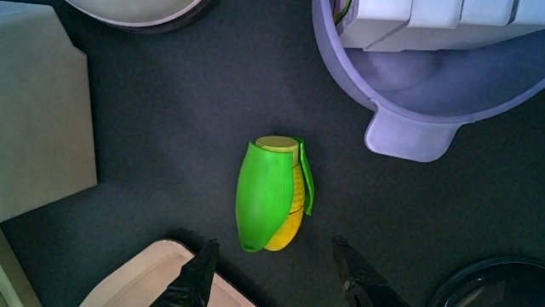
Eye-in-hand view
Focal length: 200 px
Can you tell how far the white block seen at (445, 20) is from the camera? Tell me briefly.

In this image, the depth of the white block seen at (445, 20) is roughly 8.3 centimeters.

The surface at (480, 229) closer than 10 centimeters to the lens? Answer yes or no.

no

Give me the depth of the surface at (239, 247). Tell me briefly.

In camera coordinates, the surface at (239, 247) has a depth of 16.3 centimeters.

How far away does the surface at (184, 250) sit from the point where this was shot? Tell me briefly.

The surface at (184, 250) has a depth from the camera of 14.9 centimeters.

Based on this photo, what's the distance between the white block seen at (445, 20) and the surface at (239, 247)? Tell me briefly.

Between the white block seen at (445, 20) and the surface at (239, 247), the distance is 18.2 centimeters.

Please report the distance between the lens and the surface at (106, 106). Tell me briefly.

The surface at (106, 106) appears at a camera distance of 14.1 centimeters.

